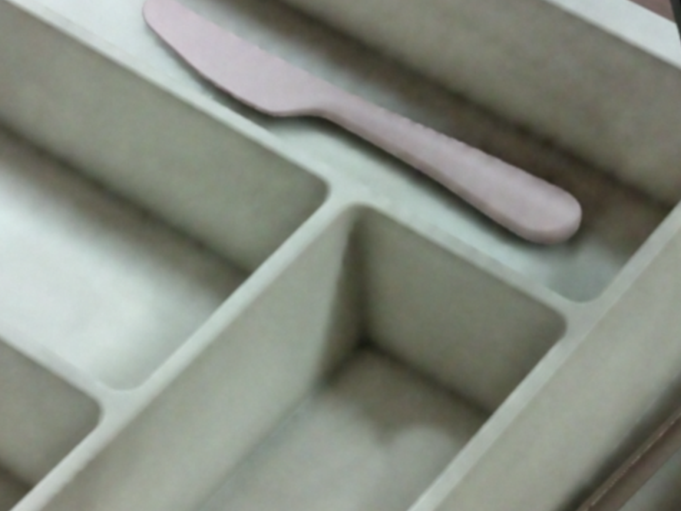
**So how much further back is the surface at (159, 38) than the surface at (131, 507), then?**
about 0.150 m

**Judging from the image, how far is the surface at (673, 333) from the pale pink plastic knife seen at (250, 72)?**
about 0.174 m

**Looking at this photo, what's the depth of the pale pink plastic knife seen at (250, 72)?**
about 0.784 m

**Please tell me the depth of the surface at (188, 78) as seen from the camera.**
about 0.789 m

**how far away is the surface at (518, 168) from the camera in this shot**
about 0.755 m

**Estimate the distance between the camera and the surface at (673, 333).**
about 0.701 m

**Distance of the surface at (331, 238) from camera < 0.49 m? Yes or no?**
no

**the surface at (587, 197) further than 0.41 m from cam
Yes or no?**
yes

